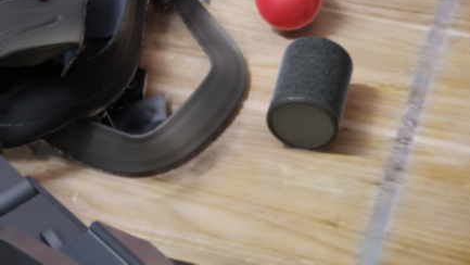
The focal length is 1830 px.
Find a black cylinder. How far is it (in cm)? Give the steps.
Position in the image: (310, 110)
Opposite edges: (296, 148), (323, 38)
Apparent size = sqrt((323 - 296)^2 + (148 - 38)^2) = 113 px
True size ≈ 12.3 cm
Distance = focal length * true size / apparent size = 1830 * 12.3 / 113 = 199.2 cm
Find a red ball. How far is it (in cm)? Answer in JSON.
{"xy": [282, 8], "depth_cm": 205.2}
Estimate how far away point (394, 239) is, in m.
1.882
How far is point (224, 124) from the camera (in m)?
2.001
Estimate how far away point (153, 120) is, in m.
1.987
